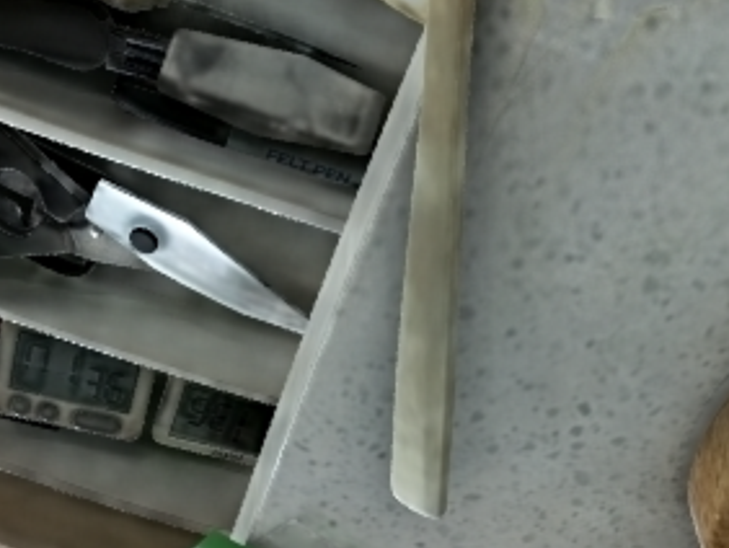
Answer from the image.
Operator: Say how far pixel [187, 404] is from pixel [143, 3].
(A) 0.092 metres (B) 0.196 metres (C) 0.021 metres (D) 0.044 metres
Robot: B
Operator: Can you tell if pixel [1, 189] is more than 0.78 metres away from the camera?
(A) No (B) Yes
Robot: A
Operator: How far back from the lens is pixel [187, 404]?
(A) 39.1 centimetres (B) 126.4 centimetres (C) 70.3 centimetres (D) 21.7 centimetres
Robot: A
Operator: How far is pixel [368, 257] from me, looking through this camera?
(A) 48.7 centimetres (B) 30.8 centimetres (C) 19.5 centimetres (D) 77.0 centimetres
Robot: C
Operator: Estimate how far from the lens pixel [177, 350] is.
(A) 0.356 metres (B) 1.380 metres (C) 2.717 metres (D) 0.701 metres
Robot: A
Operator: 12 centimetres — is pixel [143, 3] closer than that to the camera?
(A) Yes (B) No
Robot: B
